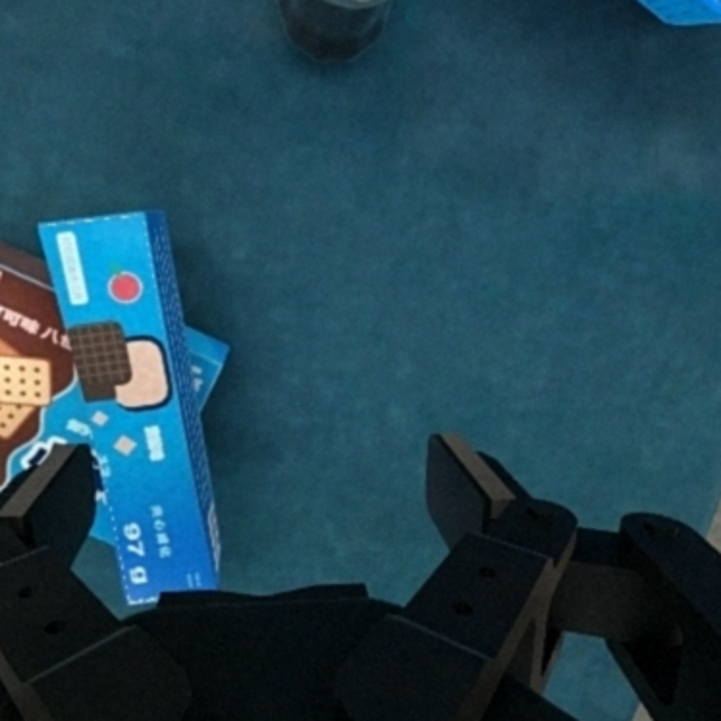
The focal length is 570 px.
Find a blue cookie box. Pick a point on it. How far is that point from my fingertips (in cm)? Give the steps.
Where the fingertips would meet: at (262, 464), depth ≈ 15.2 cm
Blue cookie box: at (133, 292), depth ≈ 28.2 cm
Forward = object depth - fingertip depth = 28.2 - 15.2 = 13.0 cm
Right of the fingertips ≈ -7.2 cm
Down from the fingertips ≈ -5.7 cm
Straight-line distance = √(forward² + right² + down²) = √(13.0² + (-7.2)² + (-5.7)²) = 15.9 cm
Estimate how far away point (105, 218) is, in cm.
27.4
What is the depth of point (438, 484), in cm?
13.9
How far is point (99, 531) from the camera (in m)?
0.36
